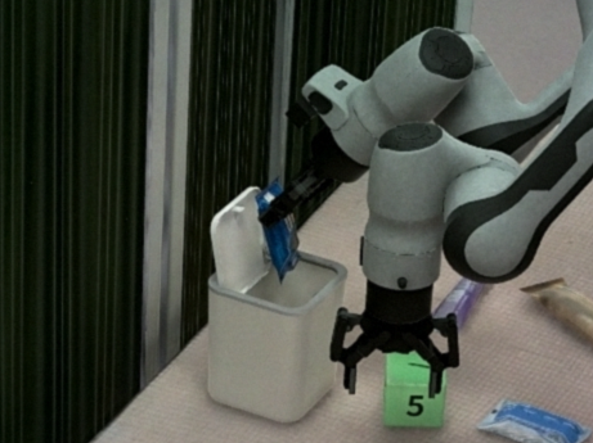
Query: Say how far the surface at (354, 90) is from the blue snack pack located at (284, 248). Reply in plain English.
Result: The surface at (354, 90) and the blue snack pack located at (284, 248) sit about 0.24 meters from each other.
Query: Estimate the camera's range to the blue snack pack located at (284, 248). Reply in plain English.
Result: The camera is separated from the blue snack pack located at (284, 248) by 3.52 meters.
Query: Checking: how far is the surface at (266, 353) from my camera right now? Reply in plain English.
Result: The estimated depth of the surface at (266, 353) from the camera is 3.54 meters.
